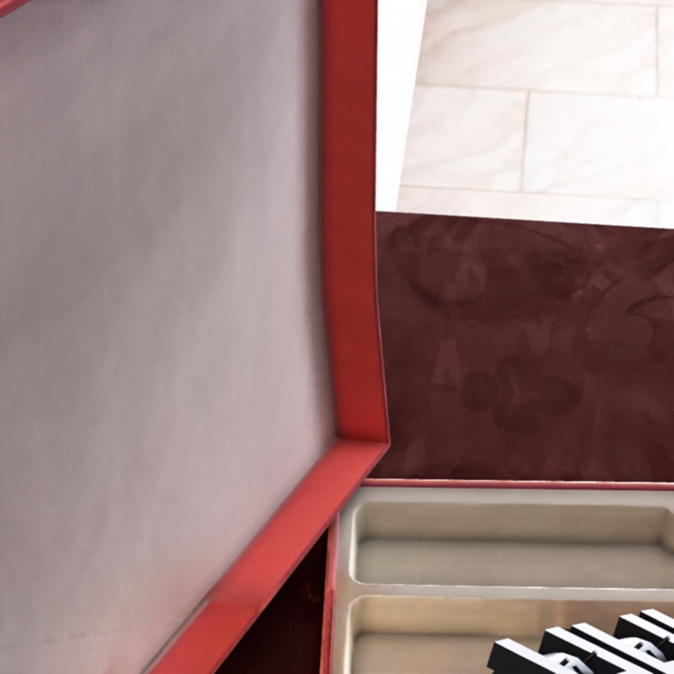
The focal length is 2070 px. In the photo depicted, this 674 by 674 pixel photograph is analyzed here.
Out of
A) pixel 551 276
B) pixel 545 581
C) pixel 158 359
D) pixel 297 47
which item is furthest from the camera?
pixel 551 276

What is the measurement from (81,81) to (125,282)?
67 mm

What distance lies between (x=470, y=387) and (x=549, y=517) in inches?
3.44

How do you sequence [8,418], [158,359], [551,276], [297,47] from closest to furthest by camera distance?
[8,418] → [158,359] → [297,47] → [551,276]

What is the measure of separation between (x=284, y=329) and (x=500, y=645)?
280 millimetres

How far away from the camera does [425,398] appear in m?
0.792

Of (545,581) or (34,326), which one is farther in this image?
(545,581)

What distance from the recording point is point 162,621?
63.9cm

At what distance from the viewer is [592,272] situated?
2.777 feet

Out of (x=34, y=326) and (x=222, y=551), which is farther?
(x=222, y=551)

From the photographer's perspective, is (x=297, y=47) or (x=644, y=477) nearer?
(x=297, y=47)

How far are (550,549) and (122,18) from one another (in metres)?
0.270

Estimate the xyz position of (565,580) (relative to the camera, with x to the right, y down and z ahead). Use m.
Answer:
(0.079, 0.084, 0.718)

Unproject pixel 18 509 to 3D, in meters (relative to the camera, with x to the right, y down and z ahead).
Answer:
(-0.084, 0.045, 0.546)

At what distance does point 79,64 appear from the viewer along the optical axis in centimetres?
53.9

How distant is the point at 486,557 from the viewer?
2.383 feet

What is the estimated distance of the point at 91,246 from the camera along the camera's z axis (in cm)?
56.1

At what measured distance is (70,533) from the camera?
0.578 metres

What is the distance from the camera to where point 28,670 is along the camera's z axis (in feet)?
1.859

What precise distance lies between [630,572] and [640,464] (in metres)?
0.057

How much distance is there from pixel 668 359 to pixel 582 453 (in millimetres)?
64

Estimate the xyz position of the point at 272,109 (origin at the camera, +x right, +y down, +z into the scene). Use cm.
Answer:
(-2.1, -7.3, 66.3)

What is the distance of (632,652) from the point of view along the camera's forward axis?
0.458 meters
